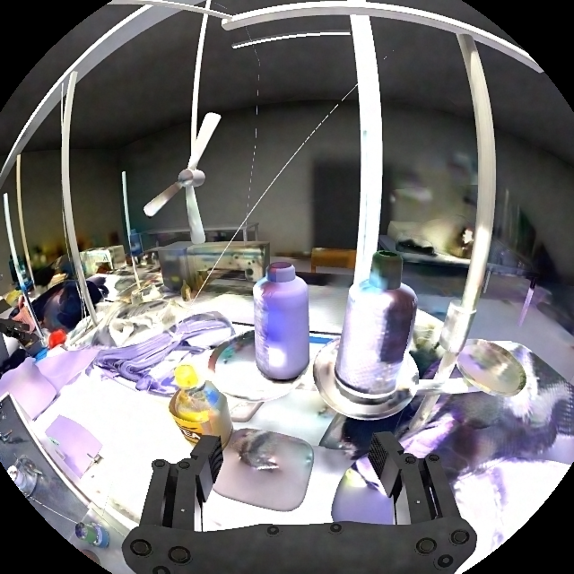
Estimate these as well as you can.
Query: Not the pixel distance, the real one: how far is pixel (458, 324) from the thread stand @ (499, 378) (millimetres)?
Result: 132
Query: Say the depth of the lilac thread cone @ (272, 332). (in millimetres)
Result: 213
Query: Distance from camera to pixel (369, 50): does it exceed 500mm?
Result: Nope.
Query: What's the distance between the lilac thread cone @ (272, 332) and pixel (217, 460) (millimetres)?
Result: 138
Query: For the log: distance between pixel (369, 50) and pixel (377, 471) (millimetres)?
Result: 533
Query: Give me the range from the camera to pixel (217, 460). (in millimetres)
Result: 80
